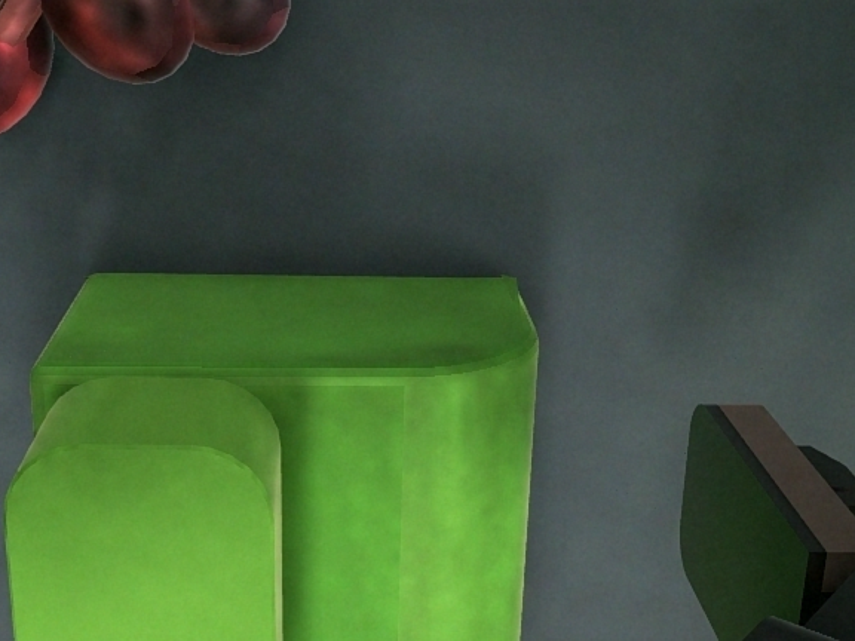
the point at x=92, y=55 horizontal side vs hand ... left
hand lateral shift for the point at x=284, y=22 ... 6 mm left
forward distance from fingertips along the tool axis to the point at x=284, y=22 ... 23 mm
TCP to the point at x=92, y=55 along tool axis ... 12 mm
